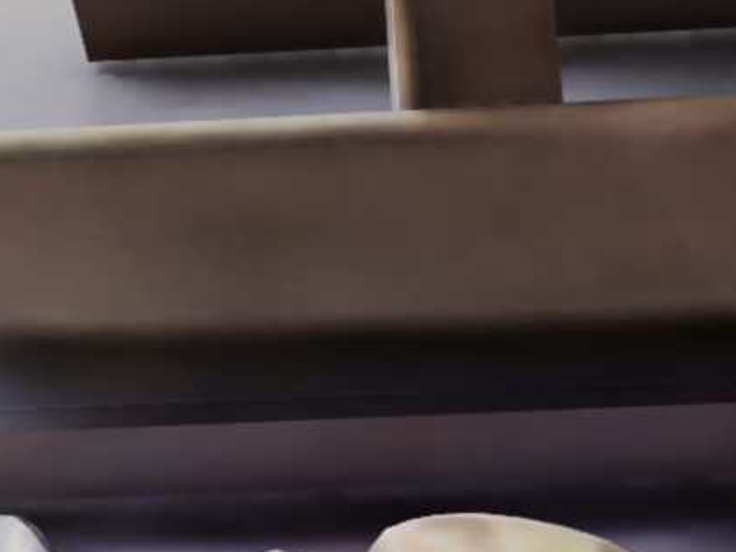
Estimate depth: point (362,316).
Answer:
about 21.1 centimetres
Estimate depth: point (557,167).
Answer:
about 21.8 centimetres
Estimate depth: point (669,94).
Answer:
about 39.8 centimetres
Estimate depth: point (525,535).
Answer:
about 18.8 centimetres
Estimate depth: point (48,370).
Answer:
about 20.8 centimetres
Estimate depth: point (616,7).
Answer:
about 43.7 centimetres
